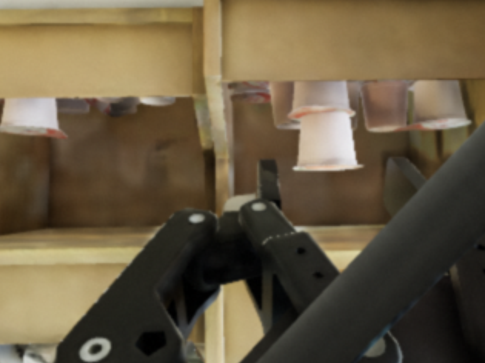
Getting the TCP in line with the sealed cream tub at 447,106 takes 82 millimetres right and 9 millimetres up.
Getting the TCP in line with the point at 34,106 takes 157 millimetres left and 10 millimetres up.
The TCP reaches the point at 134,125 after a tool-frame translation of 138 millimetres left, 42 millimetres down and 199 millimetres forward.
